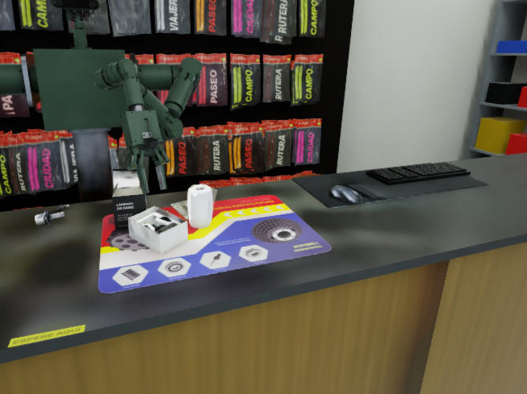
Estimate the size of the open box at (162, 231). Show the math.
Actual size ≈ 16.3 cm
Edges: (132, 216), (182, 242)
Size in the image = √((182 − 132)² + (242 − 216)²) = 56 px
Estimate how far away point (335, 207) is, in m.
1.164
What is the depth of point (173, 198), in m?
1.224
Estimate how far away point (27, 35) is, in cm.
207.6
